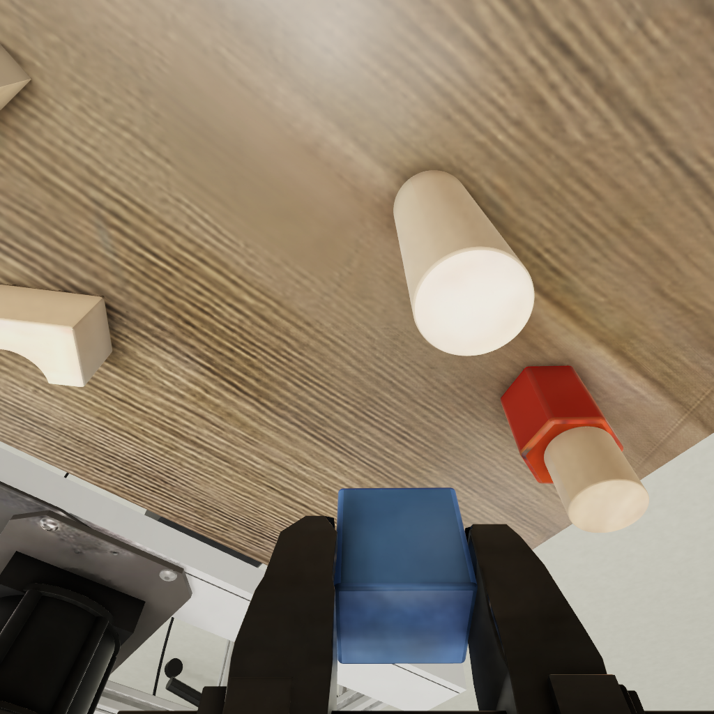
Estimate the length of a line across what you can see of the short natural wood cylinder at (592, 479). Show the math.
Real span ≈ 2.8 cm
Edges: (559, 496), (628, 462)
Apparent span = √((628 - 559)² + (496 - 462)²) = 77 px
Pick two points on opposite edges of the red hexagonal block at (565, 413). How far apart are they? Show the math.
Real span ≈ 3.7 cm
Edges: (516, 445), (592, 397)
Apparent span = √((592 - 516)² + (445 - 397)²) = 90 px
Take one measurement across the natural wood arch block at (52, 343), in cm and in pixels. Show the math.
Real span ≈ 3.9 cm
Edges: (48, 382), (59, 291)
Apparent span = √((59 - 48)² + (382 - 291)²) = 92 px
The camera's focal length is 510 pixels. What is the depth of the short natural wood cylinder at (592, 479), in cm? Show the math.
Distance = focal length · real span / apparent span = 510 · 2.8 / 77 = 18.5 cm
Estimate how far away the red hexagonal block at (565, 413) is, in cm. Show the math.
Distance = focal length · real span / apparent span = 510 · 3.7 / 90 = 21.0 cm
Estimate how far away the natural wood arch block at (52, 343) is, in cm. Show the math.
Distance = focal length · real span / apparent span = 510 · 3.9 / 92 = 21.6 cm
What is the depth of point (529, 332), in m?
0.23
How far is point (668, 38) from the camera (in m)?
0.17
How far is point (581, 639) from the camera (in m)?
0.09
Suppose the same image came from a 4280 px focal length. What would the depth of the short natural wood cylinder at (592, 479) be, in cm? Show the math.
Distance = focal length · real span / apparent span = 4280 · 2.8 / 77 = 155.6 cm
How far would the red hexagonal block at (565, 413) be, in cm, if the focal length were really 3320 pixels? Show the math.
Distance = focal length · real span / apparent span = 3320 · 3.7 / 90 = 136.5 cm
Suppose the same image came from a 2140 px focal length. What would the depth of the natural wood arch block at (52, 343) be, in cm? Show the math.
Distance = focal length · real span / apparent span = 2140 · 3.9 / 92 = 90.7 cm
